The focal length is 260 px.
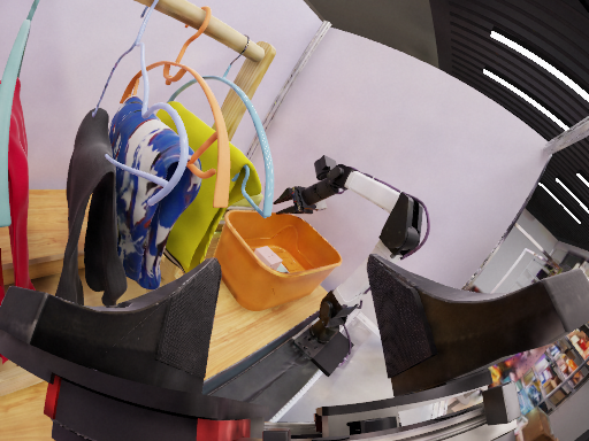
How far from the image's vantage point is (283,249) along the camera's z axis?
40.14 inches

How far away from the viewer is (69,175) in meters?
0.31

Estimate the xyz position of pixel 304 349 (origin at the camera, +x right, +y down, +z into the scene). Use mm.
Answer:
(26, 339, 632)

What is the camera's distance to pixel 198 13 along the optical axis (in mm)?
242

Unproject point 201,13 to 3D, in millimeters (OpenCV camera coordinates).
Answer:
(-118, -264, 247)

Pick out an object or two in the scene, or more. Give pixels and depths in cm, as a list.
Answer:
- orange hanger [217,202]: 22.4 cm
- wooden clothes rack [260,62]: 38.1 cm
- light blue hanger [268,175]: 28.4 cm
- dark grey trousers [83,177]: 21.7 cm

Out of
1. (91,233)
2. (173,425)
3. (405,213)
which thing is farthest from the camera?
(405,213)

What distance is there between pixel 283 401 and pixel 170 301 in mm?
539

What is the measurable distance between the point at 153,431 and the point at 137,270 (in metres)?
0.39

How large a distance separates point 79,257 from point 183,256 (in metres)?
0.30

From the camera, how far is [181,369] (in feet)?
0.28

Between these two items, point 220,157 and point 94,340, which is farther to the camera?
point 220,157

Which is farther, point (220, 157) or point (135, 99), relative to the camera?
point (135, 99)

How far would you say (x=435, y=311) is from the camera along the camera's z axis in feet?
0.24

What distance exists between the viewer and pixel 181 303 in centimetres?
9.4

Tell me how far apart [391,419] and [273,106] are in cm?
119.8

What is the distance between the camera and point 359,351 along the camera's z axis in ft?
2.47

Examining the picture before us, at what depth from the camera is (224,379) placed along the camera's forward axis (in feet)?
1.57
